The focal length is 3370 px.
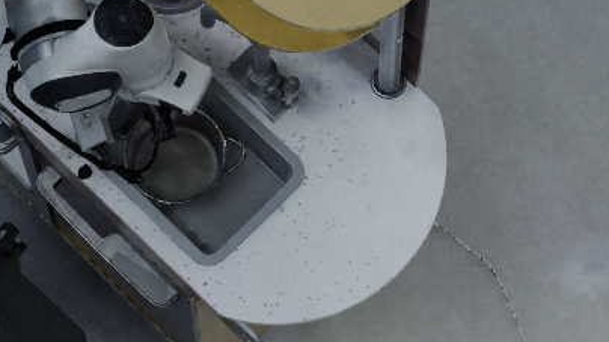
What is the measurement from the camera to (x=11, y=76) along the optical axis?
407.4cm

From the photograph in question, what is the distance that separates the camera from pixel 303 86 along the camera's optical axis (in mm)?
4288

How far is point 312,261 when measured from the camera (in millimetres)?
4228

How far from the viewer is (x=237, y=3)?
4060 millimetres

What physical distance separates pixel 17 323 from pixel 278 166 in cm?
43.5

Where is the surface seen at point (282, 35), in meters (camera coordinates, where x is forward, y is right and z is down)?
(4.050, -0.026, -0.163)

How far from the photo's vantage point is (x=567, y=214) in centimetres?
483.0

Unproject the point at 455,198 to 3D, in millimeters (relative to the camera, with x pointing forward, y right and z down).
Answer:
(4837, 217, 39)

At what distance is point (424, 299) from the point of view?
479.7cm

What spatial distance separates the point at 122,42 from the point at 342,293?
47.8 cm

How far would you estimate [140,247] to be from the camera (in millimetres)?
4318

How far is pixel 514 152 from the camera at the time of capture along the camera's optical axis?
4.855m

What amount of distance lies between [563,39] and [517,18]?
2.85 inches

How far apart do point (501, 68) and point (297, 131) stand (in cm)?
68.9

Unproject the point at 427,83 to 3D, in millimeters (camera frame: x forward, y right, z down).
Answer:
(4882, 177, -126)

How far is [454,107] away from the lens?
487.2 centimetres

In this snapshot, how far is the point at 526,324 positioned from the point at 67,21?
1.062 m

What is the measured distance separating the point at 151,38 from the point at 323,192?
39.1cm
